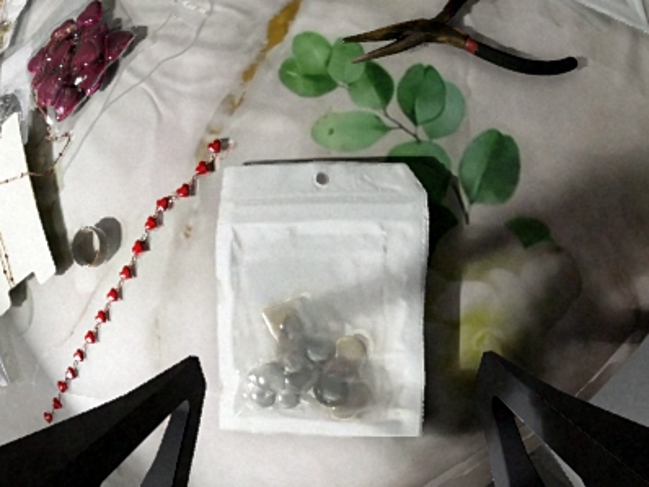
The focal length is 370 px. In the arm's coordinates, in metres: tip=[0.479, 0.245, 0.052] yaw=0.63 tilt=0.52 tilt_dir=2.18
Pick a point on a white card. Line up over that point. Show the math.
White card: at (2, 222)
Where the gripper would land: (339, 362)
Gap right in the picture ≈ -0.170 m
Gap up in the picture ≈ 0.049 m
Picture right, in the arm's axes = (cos(yaw), sin(yaw)) = (cos(0.63), sin(0.63)) = (0.808, 0.589)
Picture up, in the arm's axes = (-sin(yaw), cos(yaw)) = (-0.589, 0.808)
Move = gap right × picture right + gap up × picture up = -0.170 × (0.808, 0.589) + 0.049 × (-0.589, 0.808) = (-0.166, -0.061) m
Goal = tip + move = (0.479, 0.245) + (-0.166, -0.061) = (0.313, 0.184) m
Distance to move = √((-0.166)² + (-0.061)²) = 0.177 m
Already lined up (within 0.02 m)? 0.177 ≥ 0.02, so no
